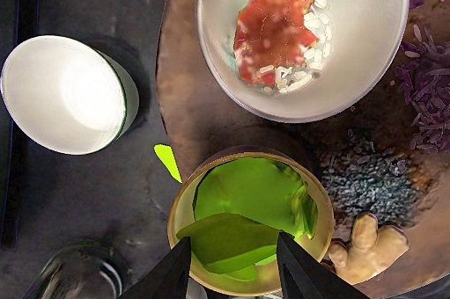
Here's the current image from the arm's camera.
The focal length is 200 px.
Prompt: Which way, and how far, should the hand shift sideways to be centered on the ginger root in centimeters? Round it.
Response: It's 13 cm to the right.

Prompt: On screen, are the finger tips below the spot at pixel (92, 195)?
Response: Yes.

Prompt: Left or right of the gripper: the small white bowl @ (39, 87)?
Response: Pretty sure it's left.

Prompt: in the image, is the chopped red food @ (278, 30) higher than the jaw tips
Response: Yes.

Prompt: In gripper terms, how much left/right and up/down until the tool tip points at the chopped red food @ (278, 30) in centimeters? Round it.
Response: Move the gripper 3 cm to the right and 11 cm up.

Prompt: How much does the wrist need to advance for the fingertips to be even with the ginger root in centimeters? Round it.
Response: Estimated 6 cm.

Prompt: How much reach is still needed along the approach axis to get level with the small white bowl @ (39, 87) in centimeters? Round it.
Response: About 14 cm.

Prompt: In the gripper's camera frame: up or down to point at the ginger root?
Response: Down.

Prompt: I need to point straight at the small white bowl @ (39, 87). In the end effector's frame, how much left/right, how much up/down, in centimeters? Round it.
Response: The in-plane displacement from the gripper axis to the small white bowl @ (39, 87) amounts to 20 cm to the left and 7 cm up.

